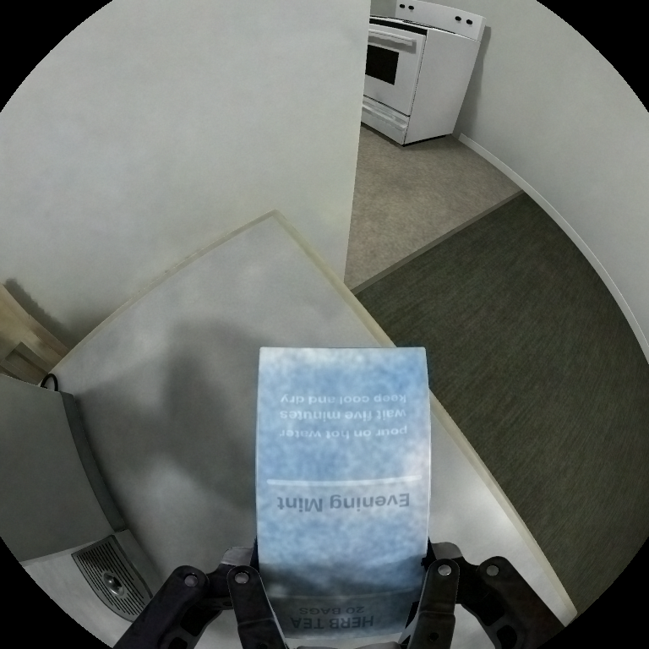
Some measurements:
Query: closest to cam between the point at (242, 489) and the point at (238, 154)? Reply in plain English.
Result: Between the point at (242, 489) and the point at (238, 154), the lens is nearest to the point at (242, 489).
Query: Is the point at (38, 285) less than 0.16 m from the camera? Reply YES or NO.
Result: NO
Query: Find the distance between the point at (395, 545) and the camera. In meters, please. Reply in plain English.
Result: From the lens, the point at (395, 545) is about 0.071 m away.
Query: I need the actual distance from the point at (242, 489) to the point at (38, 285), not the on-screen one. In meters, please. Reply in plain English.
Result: The actual distance between the point at (242, 489) and the point at (38, 285) is close to 0.445 m.
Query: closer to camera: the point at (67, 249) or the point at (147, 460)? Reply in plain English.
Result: For the point at (67, 249) versus the point at (147, 460), closer to the camera is the point at (147, 460).
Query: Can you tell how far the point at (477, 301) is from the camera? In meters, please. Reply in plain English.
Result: The depth of the point at (477, 301) is 1.094 m.
